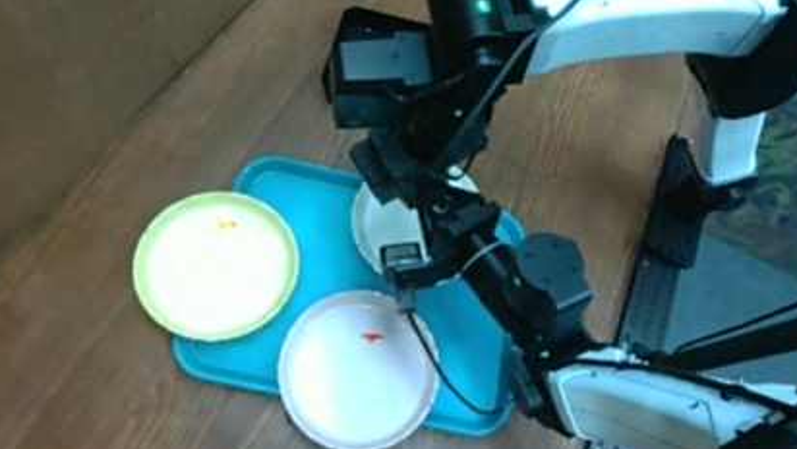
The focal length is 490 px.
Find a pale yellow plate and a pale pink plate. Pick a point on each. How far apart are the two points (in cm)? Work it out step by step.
Pale yellow plate: pixel (209, 264), depth ~ 60.7 cm
Pale pink plate: pixel (382, 382), depth ~ 57.9 cm
Difference in the image plane ~ 25.5 cm
Depth difference = 60.7 - 57.9 = 2.8 cm
Straight-line distance = sqrt(difference in the image plane**2 + depth difference**2) = sqrt(25.5**2 + 2.8**2) = 25.7 cm
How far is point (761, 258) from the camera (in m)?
1.632
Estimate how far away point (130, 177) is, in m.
0.665
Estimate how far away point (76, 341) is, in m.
0.565
